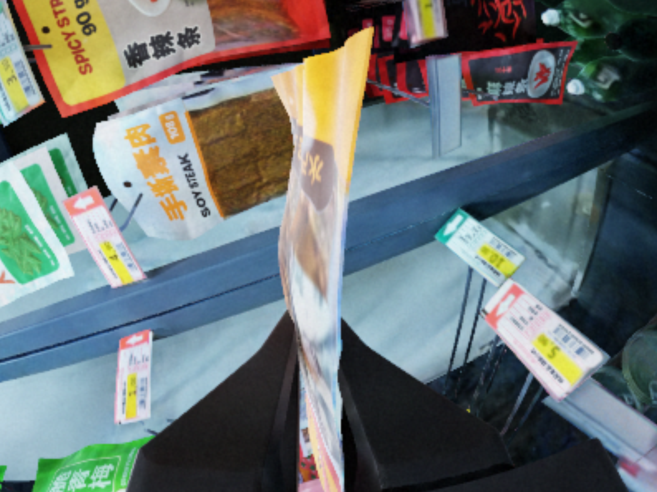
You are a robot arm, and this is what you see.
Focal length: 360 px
From where the camera sits, does the snack packet located at (326, 176) lie nearer than the blank price tag holder located at (603, 413)? (Y/N) Y.
How much distance separates the camera from point (118, 139)? 29.2 cm.
Estimate the camera's range to point (288, 224). 9.7 cm.
i need the depth for point (575, 10) 32.2 cm.
i need the depth for point (0, 70) 16.3 cm.
Which of the two, point (608, 431) or point (280, 151), is further from the camera? Point (280, 151).
Distance from the snack packet located at (326, 176) to the blank price tag holder located at (603, 413)? 24.8 cm.
Could you estimate how far point (209, 100) is from the camera? 29.8 cm.
